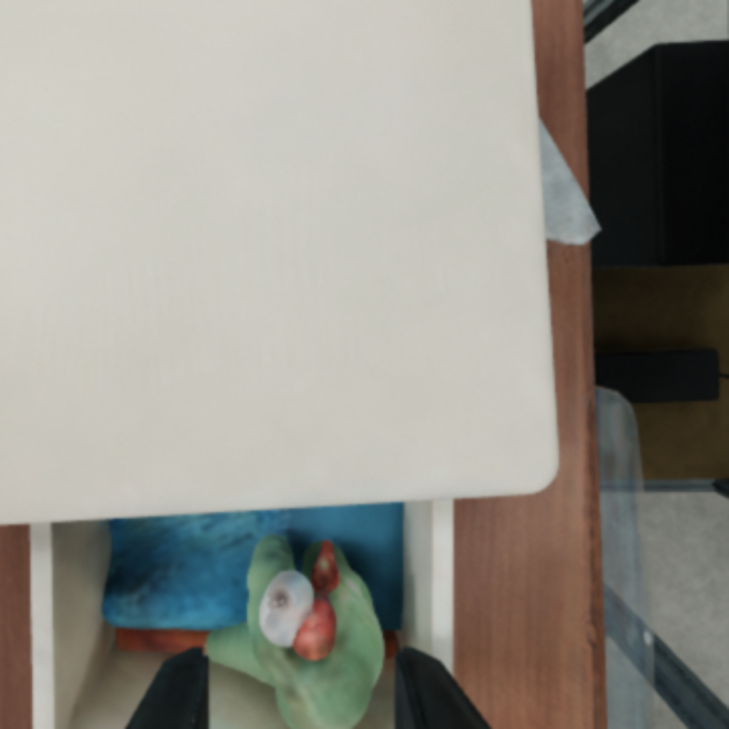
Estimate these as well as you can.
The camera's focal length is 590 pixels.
Prompt: Which lies nearer to the arm's fingertips, pixel (640, 191) or the green plush toy at (327, 608)?
A. the green plush toy at (327, 608) B. pixel (640, 191)
Response: A

Prompt: How do I get my jaws over to pixel (335, 509)? Need all three directions.
A. right 0.01 metres, up 0.03 metres and forward 0.05 metres B. right 0.01 metres, down 0.03 metres and forward 0.05 metres
Response: A

